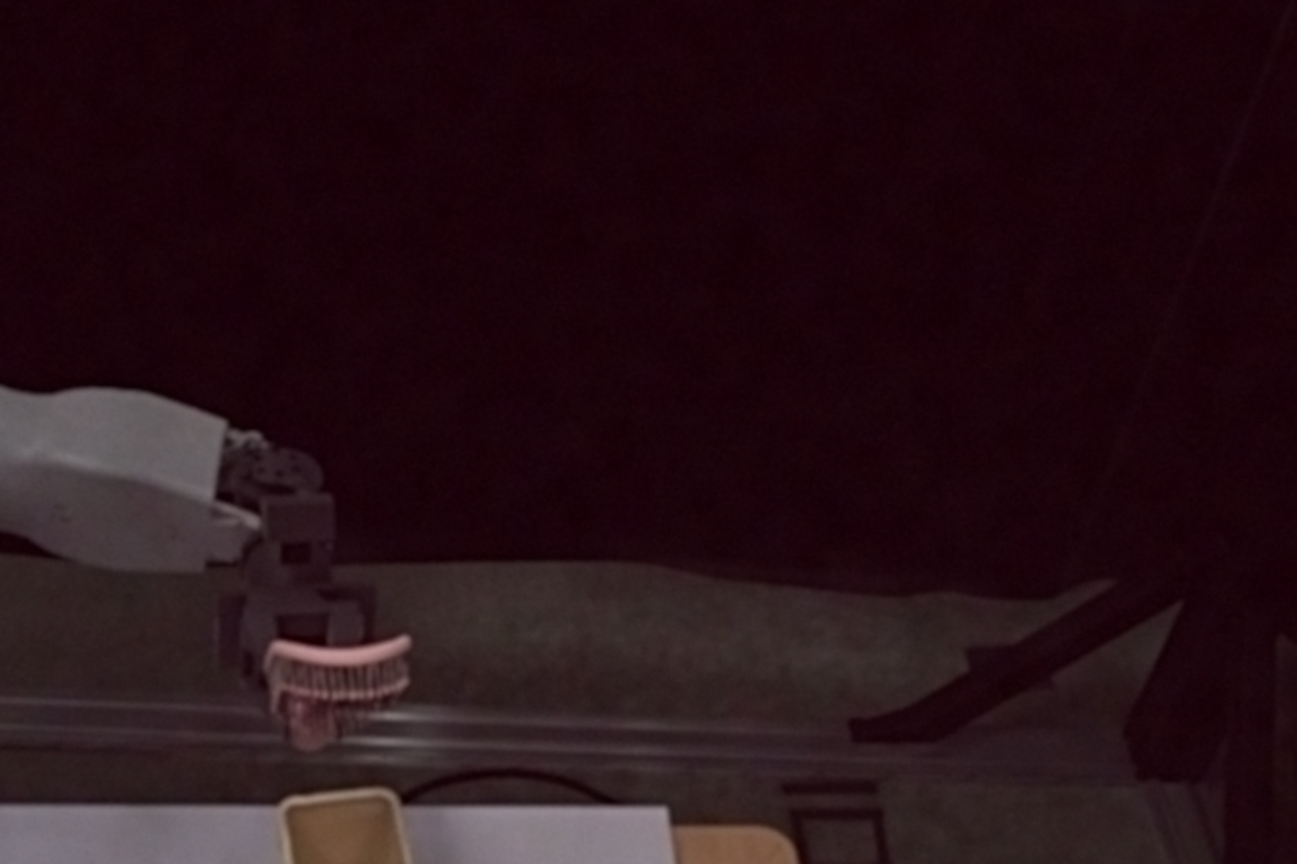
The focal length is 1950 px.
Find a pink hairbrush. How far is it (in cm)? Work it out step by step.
Pixel: (345, 672)
Edge pixels: (272, 697), (399, 691)
Apparent size = √((399 − 272)² + (697 − 691)²) = 127 px
Physical size ≈ 7.2 cm
Depth = focal length × physical size / apparent size = 1950 × 7.2 / 127 = 110.6 cm
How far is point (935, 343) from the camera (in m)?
2.257
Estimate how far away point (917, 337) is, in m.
2.251
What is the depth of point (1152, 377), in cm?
234.1
